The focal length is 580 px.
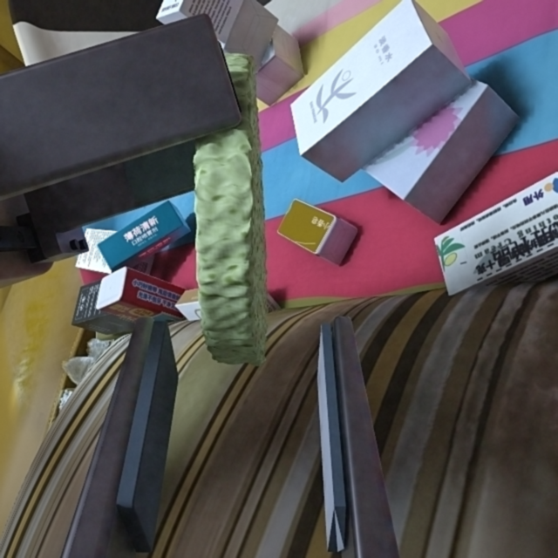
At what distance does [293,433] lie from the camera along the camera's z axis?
0.249 metres

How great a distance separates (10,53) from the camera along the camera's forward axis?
711 millimetres

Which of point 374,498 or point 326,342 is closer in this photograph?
point 374,498

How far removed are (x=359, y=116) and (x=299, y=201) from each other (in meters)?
0.092

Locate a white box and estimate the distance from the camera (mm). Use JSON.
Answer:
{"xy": [338, 105], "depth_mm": 292}

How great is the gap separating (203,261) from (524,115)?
233mm

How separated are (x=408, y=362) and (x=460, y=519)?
0.067 meters

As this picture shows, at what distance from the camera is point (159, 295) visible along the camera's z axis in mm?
453

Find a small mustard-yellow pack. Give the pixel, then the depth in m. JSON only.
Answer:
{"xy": [333, 248], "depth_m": 0.345}

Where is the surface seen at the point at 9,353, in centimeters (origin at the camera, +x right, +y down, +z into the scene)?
(-29.0, 8.0, 62.6)

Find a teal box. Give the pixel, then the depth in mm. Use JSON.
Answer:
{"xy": [169, 230], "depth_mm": 473}

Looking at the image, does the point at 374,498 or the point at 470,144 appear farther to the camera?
the point at 470,144

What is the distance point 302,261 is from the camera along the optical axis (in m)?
0.377

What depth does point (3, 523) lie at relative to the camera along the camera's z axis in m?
0.535

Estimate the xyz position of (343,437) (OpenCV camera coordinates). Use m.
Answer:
(0.012, 0.030, 0.110)

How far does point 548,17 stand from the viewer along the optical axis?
29.9cm

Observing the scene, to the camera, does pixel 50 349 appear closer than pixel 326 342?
No

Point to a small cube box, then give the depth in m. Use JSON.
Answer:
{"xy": [288, 71], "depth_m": 0.444}

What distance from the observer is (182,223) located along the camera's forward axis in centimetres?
47.3

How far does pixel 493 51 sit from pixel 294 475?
248mm

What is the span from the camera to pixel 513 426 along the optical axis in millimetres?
195

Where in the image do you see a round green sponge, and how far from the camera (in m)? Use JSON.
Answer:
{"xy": [245, 275], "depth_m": 0.120}
